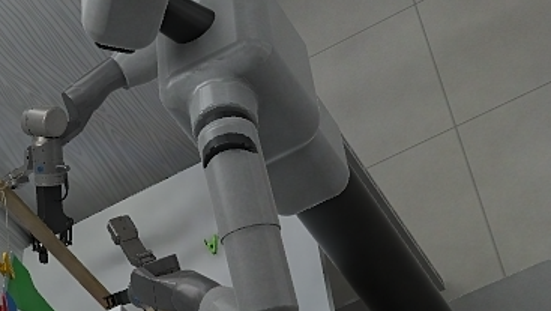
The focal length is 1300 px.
<question>Please report the distance between the lens and the green triangle flag at (x=20, y=290). Use meters.</question>
<answer>I'd estimate 2.17 m.</answer>
<question>Compute the depth of point (x=299, y=160) in camera coordinates. Use meters.</question>
<answer>The camera is 2.13 m from point (x=299, y=160).</answer>
<question>Measure how much further back point (x=539, y=199) is relative to point (x=338, y=160). Use meters.</question>
<answer>Around 1.11 m, I think.</answer>
<question>How far is point (x=186, y=29) from me, looking through this camera? Use meters.</question>
<answer>Roughly 2.00 m from the viewpoint.</answer>
